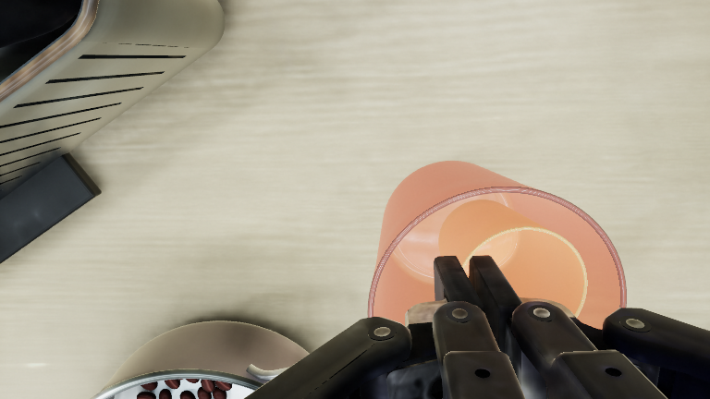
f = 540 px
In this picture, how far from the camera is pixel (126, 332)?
9.8 inches, roughly.
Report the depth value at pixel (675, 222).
9.3 inches, roughly.
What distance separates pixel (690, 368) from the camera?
About 4.2 inches from the camera.
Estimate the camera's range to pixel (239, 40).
It's about 8.5 inches away.
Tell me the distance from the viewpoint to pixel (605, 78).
It's roughly 8.7 inches from the lens.
